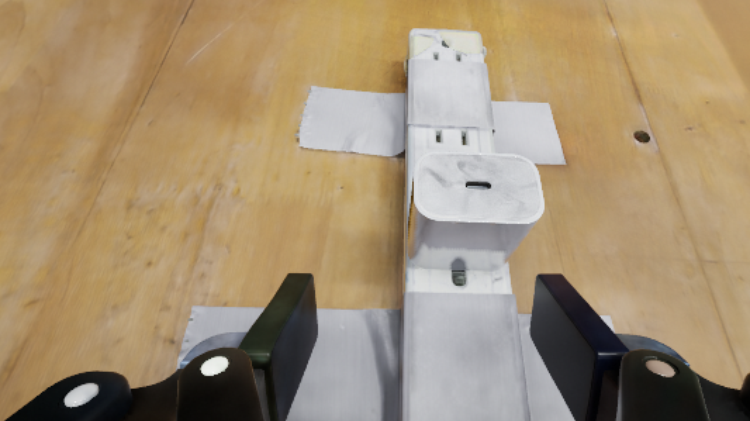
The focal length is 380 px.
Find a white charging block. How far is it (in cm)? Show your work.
Location: (498, 197)
Opposite edges: (409, 209), (541, 214)
Span in pixels = √((541 − 409)² + (214 − 209)²) = 132 px
Physical span ≈ 4.1 cm
Depth = focal length × physical span / span in pixels = 380 × 4.1 / 132 = 11.8 cm
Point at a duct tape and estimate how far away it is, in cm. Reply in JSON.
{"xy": [462, 95], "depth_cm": 20.0}
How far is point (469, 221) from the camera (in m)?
0.117
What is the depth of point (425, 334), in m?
0.141
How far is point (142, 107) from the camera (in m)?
0.224
